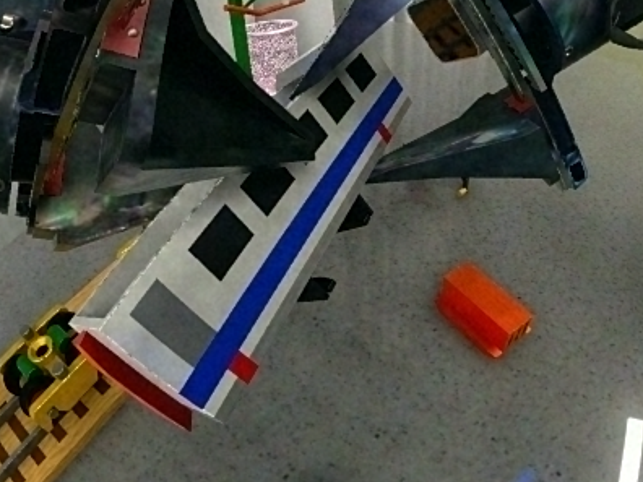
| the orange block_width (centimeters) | 3.8 |
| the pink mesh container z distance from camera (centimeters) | 59.6 |
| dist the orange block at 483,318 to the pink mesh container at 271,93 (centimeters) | 47.1 |
